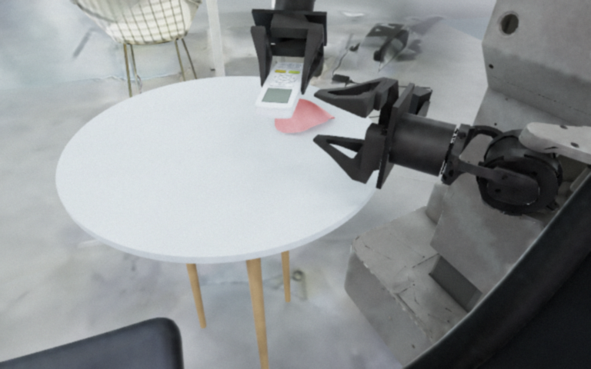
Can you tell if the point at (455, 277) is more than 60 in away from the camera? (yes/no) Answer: No.
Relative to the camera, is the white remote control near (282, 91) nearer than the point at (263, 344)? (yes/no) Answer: Yes.
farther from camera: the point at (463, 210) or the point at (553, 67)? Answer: The point at (463, 210).
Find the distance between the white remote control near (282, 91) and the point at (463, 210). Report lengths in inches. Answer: Around 18.1 in.
